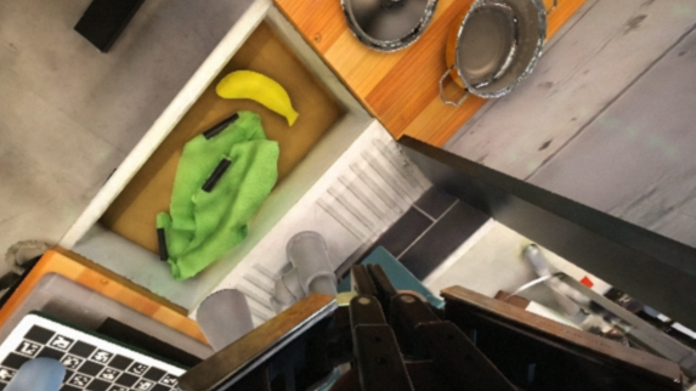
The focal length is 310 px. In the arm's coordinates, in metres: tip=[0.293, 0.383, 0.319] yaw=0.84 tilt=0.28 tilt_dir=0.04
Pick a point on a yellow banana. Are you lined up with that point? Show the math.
Yellow banana: at (254, 88)
Going straight down, the gripper lands at: (285, 155)
Error right in the picture ≈ -0.035 m
Error up in the picture ≈ 0.089 m
Picture right, in the arm's axes = (cos(yaw), sin(yaw)) = (cos(0.84), sin(0.84)) = (0.667, 0.745)
Picture up, in the arm's axes = (-sin(yaw), cos(yaw)) = (-0.745, 0.667)
Move = error right × picture right + error up × picture up = -0.035 × (0.667, 0.745) + 0.089 × (-0.745, 0.667) = (-0.090, 0.033) m
Target = tip + move = (0.293, 0.383) + (-0.090, 0.033) = (0.203, 0.416) m
Length of the move = √((-0.090)² + 0.033²) = 0.096 m
Lined up (within 0.02 m)? 0.096 ≥ 0.02, so no
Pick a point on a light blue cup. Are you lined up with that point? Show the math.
Light blue cup: at (43, 375)
Going straight down, the gripper lands at: (285, 155)
Error right in the picture ≈ -0.262 m
Error up in the picture ≈ -0.150 m
Picture right, in the arm's axes = (cos(yaw), sin(yaw)) = (cos(0.84), sin(0.84)) = (0.667, 0.745)
Picture up, in the arm's axes = (-sin(yaw), cos(yaw)) = (-0.745, 0.667)
Move = error right × picture right + error up × picture up = -0.262 × (0.667, 0.745) + (-0.150) × (-0.745, 0.667) = (-0.063, -0.295) m
Target = tip + move = (0.293, 0.383) + (-0.063, -0.295) = (0.230, 0.088) m
Length of the move = √((-0.063)² + (-0.295)²) = 0.302 m
Lined up (within 0.02 m)? 0.302 ≥ 0.02, so no
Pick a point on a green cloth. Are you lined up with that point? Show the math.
Green cloth: at (239, 180)
Going straight down, the gripper lands at: (285, 155)
Error right in the picture ≈ -0.063 m
Error up in the picture ≈ -0.016 m
Picture right, in the arm's axes = (cos(yaw), sin(yaw)) = (cos(0.84), sin(0.84)) = (0.667, 0.745)
Picture up, in the arm's axes = (-sin(yaw), cos(yaw)) = (-0.745, 0.667)
Move = error right × picture right + error up × picture up = -0.063 × (0.667, 0.745) + (-0.016) × (-0.745, 0.667) = (-0.030, -0.058) m
Target = tip + move = (0.293, 0.383) + (-0.030, -0.058) = (0.263, 0.325) m
Length of the move = √((-0.030)² + (-0.058)²) = 0.065 m
Lined up (within 0.02 m)? 0.065 ≥ 0.02, so no
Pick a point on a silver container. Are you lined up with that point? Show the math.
Silver container: at (516, 29)
Going straight down, the gripper lands at: (285, 155)
Error right in the picture ≈ 0.238 m
Error up in the picture ≈ 0.139 m
Picture right, in the arm's axes = (cos(yaw), sin(yaw)) = (cos(0.84), sin(0.84)) = (0.667, 0.745)
Picture up, in the arm's axes = (-sin(yaw), cos(yaw)) = (-0.745, 0.667)
Move = error right × picture right + error up × picture up = 0.238 × (0.667, 0.745) + 0.139 × (-0.745, 0.667) = (0.055, 0.270) m
Target = tip + move = (0.293, 0.383) + (0.055, 0.270) = (0.348, 0.653) m
Length of the move = √(0.055² + 0.270²) = 0.276 m
Lined up (within 0.02 m)? 0.276 ≥ 0.02, so no
